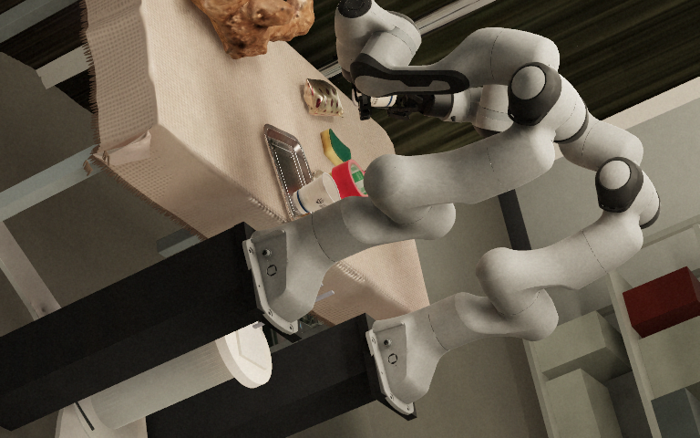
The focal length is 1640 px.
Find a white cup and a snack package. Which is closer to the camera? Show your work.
White cup: at (320, 191), depth: about 356.7 cm
Snack package: at (330, 102), depth: about 395.4 cm
Comparison: 356.7 < 395.4
Closer: white cup
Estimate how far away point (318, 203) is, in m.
3.582
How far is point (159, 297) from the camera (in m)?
3.323
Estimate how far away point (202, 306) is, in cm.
326.6
